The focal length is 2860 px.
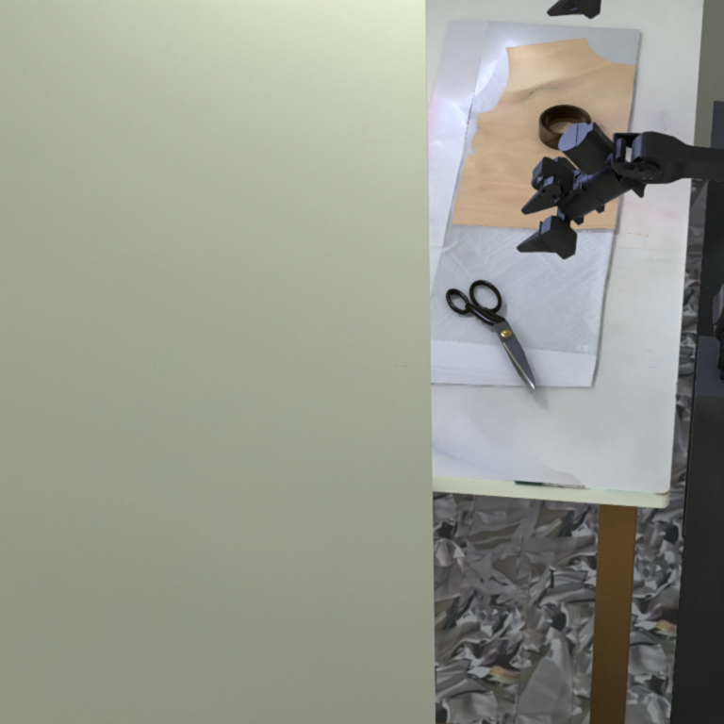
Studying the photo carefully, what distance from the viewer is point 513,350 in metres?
4.646

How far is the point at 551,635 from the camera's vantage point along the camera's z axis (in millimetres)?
5556

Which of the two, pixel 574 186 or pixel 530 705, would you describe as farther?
pixel 530 705

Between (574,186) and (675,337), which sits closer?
(574,186)

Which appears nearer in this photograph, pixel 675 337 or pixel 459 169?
pixel 675 337

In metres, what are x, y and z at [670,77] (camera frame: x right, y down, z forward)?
(0.560, -0.515, 5.187)

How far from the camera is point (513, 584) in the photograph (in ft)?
18.555

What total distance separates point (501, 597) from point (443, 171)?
1.024 meters

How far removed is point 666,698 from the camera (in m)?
5.436

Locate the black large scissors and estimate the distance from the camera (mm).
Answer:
(518,358), 4629 mm

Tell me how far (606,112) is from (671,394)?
71.9 cm

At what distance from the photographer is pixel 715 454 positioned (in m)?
4.682

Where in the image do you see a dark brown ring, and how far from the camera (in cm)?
(550,138), 502.7 cm

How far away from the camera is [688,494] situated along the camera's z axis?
475.4cm

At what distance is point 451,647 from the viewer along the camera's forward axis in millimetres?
5553

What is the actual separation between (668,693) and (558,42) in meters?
1.251

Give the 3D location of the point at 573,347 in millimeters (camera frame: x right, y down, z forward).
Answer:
(346, -24, 4673)

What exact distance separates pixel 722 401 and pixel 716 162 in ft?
1.491

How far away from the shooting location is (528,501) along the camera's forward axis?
5.819 m
